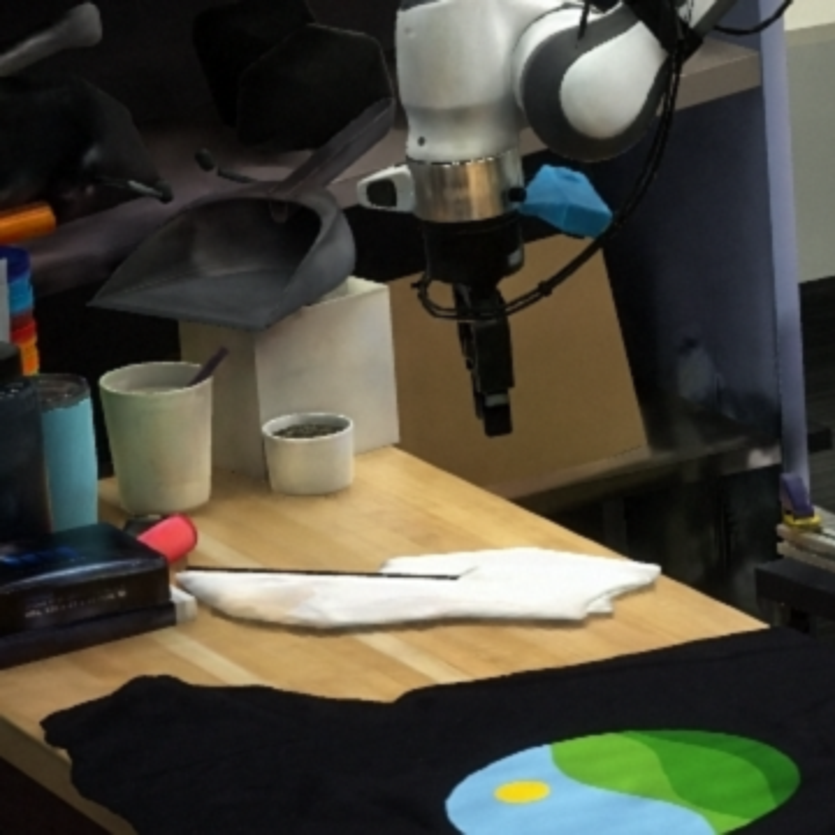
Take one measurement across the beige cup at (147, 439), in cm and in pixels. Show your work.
Actual span ≈ 9.0 cm
Edge pixels: (109, 439), (211, 439)
Span in the image = 211 − 109 = 102 px
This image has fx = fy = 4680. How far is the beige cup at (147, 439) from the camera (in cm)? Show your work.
Depth = focal length × actual span ÷ span in the image = 4680 × 9.0 ÷ 102 = 412.9 cm
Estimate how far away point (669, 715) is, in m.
3.619
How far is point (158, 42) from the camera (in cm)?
506.0
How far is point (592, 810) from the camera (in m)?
3.433
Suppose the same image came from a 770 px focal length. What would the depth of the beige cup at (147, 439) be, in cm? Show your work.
Depth = focal length × actual span ÷ span in the image = 770 × 9.0 ÷ 102 = 67.9 cm
